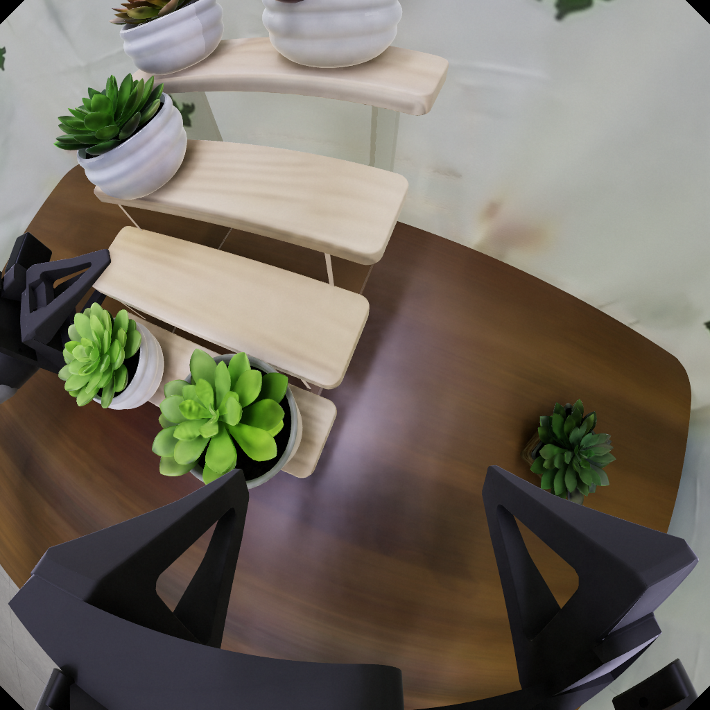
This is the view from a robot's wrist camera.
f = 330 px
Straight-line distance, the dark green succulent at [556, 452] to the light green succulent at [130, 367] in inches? 11.7
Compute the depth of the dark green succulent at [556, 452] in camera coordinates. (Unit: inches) 8.0
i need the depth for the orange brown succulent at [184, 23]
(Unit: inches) 3.6
